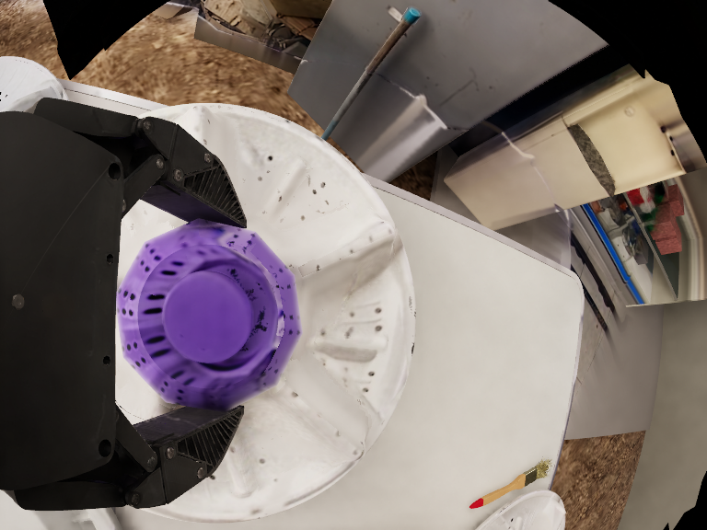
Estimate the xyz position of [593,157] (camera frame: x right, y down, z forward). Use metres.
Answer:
(0.653, -0.292, 0.768)

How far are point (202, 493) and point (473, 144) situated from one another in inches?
52.19

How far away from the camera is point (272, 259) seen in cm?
16.3

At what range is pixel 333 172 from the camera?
0.877ft

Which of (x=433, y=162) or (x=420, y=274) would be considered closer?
(x=420, y=274)

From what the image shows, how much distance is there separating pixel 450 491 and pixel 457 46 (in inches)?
30.72

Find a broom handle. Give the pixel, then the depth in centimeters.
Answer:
[411,19], 56.6 centimeters

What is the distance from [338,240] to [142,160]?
0.142 metres

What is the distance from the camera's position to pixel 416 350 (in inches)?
14.00

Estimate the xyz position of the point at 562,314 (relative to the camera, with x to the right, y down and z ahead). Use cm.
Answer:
(32.2, 7.6, 47.2)

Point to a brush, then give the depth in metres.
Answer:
[523, 482], 0.392 metres

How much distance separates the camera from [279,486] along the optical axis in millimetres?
218

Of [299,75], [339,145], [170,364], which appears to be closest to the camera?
[170,364]

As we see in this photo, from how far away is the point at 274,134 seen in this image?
0.827 feet

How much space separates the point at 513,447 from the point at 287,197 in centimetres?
42.9

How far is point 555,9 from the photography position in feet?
1.374

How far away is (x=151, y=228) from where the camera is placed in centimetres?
20.1

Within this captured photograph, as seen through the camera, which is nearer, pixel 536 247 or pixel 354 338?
pixel 354 338

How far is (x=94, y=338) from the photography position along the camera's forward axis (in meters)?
0.063
